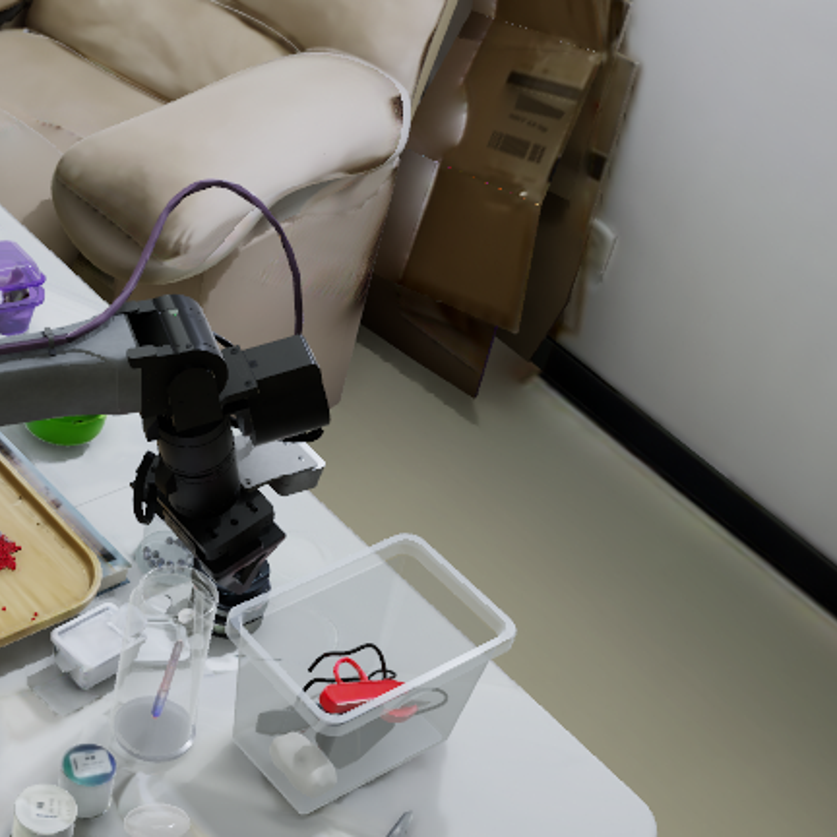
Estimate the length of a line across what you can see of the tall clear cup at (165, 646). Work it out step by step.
Physical size ≈ 18.4 cm
Edges: (146, 761), (179, 566)
Apparent size = sqrt((179 - 146)^2 + (761 - 566)^2) = 198 px
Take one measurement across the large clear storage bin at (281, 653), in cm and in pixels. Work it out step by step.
Physical size ≈ 25.7 cm
Edges: (232, 730), (485, 597)
Apparent size = sqrt((485 - 232)^2 + (730 - 597)^2) = 286 px
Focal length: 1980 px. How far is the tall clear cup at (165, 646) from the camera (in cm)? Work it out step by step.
Depth = focal length * physical size / apparent size = 1980 * 18.4 / 198 = 184.0 cm
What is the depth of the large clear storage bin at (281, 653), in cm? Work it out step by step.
Depth = focal length * physical size / apparent size = 1980 * 25.7 / 286 = 177.9 cm
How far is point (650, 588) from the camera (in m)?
3.177
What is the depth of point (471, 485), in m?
3.315
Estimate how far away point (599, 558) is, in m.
3.215
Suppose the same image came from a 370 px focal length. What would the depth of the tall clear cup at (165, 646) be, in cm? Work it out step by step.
Depth = focal length * physical size / apparent size = 370 * 18.4 / 198 = 34.4 cm
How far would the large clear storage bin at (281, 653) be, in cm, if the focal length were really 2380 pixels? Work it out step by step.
Depth = focal length * physical size / apparent size = 2380 * 25.7 / 286 = 213.9 cm
